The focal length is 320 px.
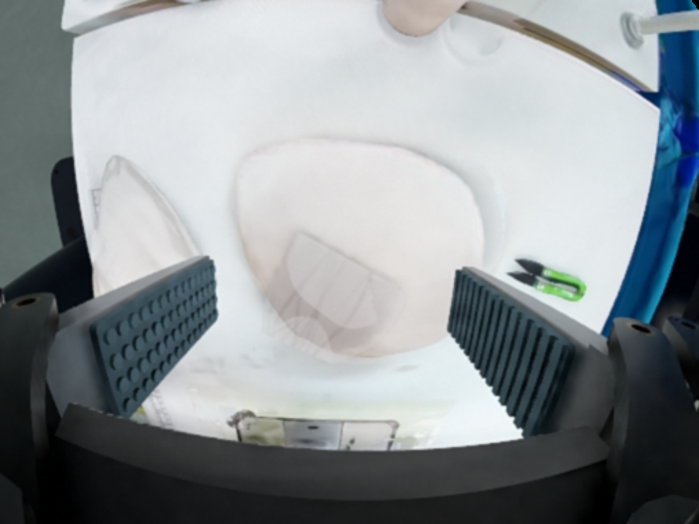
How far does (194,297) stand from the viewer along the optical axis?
0.082 meters

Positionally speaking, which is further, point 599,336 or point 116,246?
point 116,246

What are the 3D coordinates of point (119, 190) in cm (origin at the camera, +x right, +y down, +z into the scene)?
(-17.5, -5.9, 19.5)

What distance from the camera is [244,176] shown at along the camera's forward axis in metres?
0.201

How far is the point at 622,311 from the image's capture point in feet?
1.055

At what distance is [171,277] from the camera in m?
0.074

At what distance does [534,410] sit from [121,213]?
0.266 meters

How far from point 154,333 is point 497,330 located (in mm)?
81

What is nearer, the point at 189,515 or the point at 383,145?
the point at 189,515

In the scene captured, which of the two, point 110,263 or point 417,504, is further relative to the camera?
point 110,263

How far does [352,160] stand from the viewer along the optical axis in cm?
20.0

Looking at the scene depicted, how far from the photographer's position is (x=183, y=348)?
7.5cm

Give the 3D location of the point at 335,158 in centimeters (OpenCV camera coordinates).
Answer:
(-0.9, -6.7, 20.0)

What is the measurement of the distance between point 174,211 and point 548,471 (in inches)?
9.63

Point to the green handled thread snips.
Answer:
(522, 277)

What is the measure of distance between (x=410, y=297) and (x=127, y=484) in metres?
0.207

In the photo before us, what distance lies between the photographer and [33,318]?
0.088 ft

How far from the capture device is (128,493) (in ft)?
0.044
